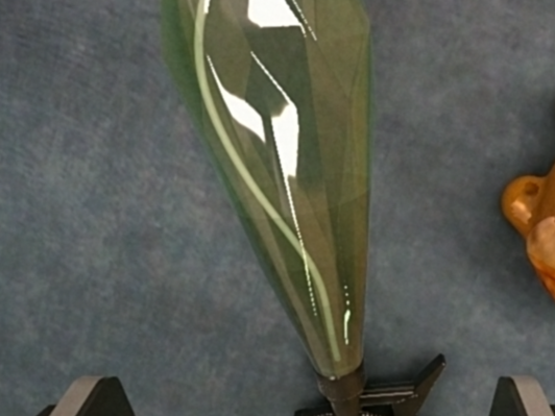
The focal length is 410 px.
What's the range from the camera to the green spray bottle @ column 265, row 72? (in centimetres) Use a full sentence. Relative to the camera, the green spray bottle @ column 265, row 72 sits at a depth of 16.0 centimetres.
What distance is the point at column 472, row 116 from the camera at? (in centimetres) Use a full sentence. Looking through the camera, the point at column 472, row 116 is about 22.8 centimetres away.
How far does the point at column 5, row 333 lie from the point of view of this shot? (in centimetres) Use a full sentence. Looking through the camera, the point at column 5, row 333 is about 32.3 centimetres away.
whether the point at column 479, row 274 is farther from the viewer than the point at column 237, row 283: no
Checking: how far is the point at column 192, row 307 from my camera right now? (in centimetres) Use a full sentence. The scene depth at the point at column 192, row 307 is 28.9 centimetres.
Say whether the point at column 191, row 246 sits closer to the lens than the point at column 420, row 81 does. no
